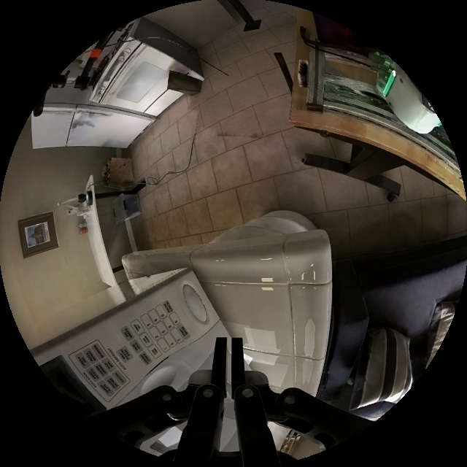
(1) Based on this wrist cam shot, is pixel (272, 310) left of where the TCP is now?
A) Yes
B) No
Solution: B
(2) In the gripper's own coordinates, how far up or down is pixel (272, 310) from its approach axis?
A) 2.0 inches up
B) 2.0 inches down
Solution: B
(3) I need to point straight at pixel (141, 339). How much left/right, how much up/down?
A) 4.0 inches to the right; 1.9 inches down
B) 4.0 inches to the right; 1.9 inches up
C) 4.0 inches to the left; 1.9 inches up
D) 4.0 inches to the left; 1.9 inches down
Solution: D
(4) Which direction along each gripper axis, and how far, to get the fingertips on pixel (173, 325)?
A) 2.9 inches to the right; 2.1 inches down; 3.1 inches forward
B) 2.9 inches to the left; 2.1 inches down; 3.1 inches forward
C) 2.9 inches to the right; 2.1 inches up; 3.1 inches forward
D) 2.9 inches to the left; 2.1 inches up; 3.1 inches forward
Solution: B
